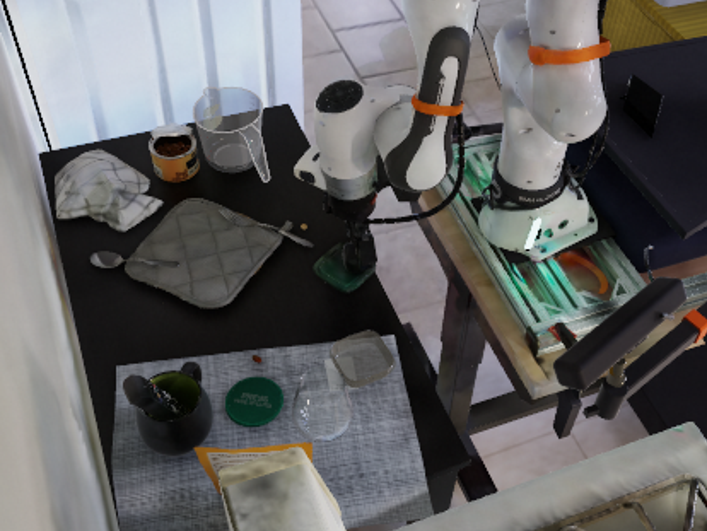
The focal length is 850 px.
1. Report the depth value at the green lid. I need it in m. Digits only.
1.30
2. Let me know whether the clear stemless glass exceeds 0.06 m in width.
Yes
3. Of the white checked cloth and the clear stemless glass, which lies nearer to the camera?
clear stemless glass
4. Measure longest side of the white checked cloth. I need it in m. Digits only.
0.21
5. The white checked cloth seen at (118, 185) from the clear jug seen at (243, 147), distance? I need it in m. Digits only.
0.23
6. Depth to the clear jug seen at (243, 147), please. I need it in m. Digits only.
1.59
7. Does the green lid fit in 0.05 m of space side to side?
No
